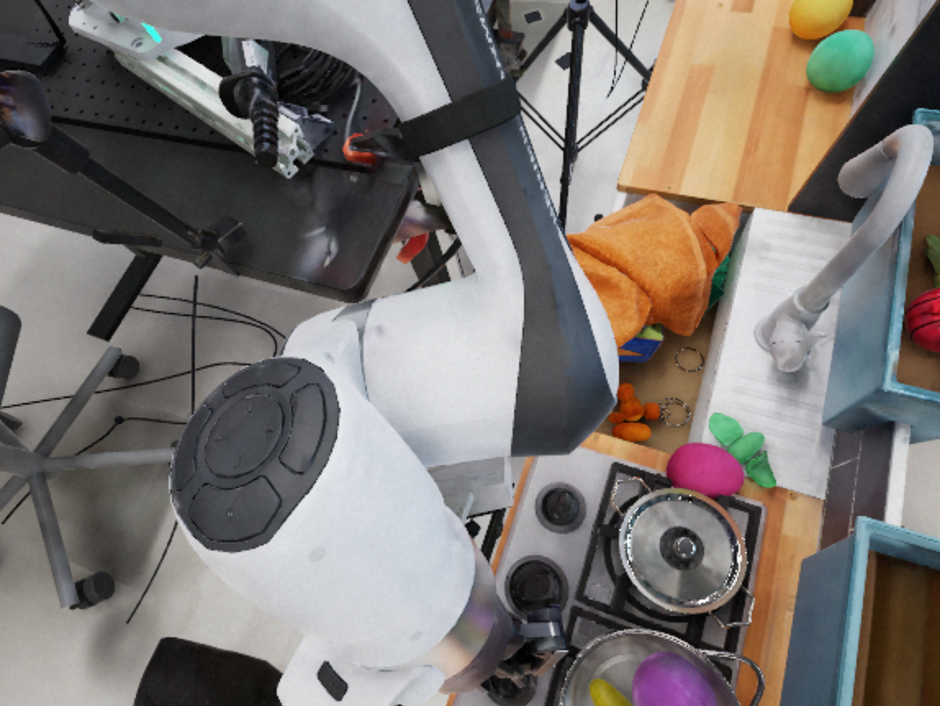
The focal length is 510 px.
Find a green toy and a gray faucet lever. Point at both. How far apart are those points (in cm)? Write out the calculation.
Green toy: at (855, 56), depth ≈ 59.3 cm
Gray faucet lever: at (793, 353), depth ≈ 46.9 cm
Difference across the image ≈ 39.0 cm
Depth difference = 59.3 − 46.9 = 12.4 cm
Distance = √(difference across the image² + depth difference²) = √(39.0² + 12.4²) = 40.9 cm
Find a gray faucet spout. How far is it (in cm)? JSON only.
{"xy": [914, 141], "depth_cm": 35.6}
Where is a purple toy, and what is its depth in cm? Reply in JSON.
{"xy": [683, 695], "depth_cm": 36.4}
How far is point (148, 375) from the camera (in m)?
1.351
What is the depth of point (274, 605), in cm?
18.0
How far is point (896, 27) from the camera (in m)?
0.565
